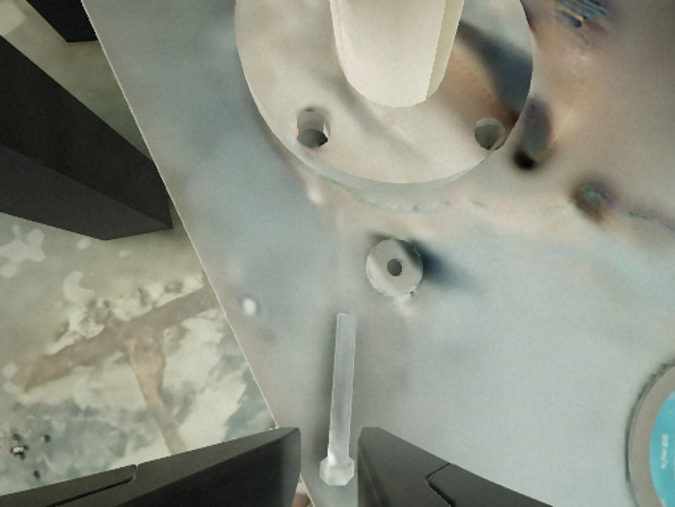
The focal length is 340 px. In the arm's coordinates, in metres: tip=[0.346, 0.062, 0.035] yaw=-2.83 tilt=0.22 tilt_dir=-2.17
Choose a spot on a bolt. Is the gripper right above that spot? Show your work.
Bolt: pixel (344, 359)
Where the gripper would land: (327, 402)
Error right in the picture ≈ 0.005 m
Error up in the picture ≈ 0.014 m
Picture right, in the arm's axes = (cos(yaw), sin(yaw)) = (cos(-2.83), sin(-2.83)) = (-0.952, -0.307)
Picture up, in the arm's axes = (-sin(yaw), cos(yaw)) = (0.307, -0.952)
Move = error right · picture right + error up · picture up = 0.005 · (-0.952, -0.307) + 0.014 · (0.307, -0.952) = (0.000, -0.015) m
New position = tip + move = (0.346, 0.062) + (0.000, -0.015) = (0.346, 0.047) m
Distance to move = √(0.000² + (-0.015)²) = 0.015 m
Lined up (within 0.02 m)? 0.015 < 0.02, so yes
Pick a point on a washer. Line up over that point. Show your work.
Washer: pixel (386, 286)
Where the gripper would land: (327, 402)
Error right in the picture ≈ 0.018 m
Error up in the picture ≈ 0.036 m
Picture right, in the arm's axes = (cos(yaw), sin(yaw)) = (cos(-2.83), sin(-2.83)) = (-0.952, -0.307)
Picture up, in the arm's axes = (-sin(yaw), cos(yaw)) = (0.307, -0.952)
Move = error right · picture right + error up · picture up = 0.018 · (-0.952, -0.307) + 0.036 · (0.307, -0.952) = (-0.006, -0.040) m
New position = tip + move = (0.346, 0.062) + (-0.006, -0.040) = (0.340, 0.022) m
Distance to move = √((-0.006)² + (-0.040)²) = 0.040 m
Lined up already (within 0.02 m)? 0.040 ≥ 0.02, so no
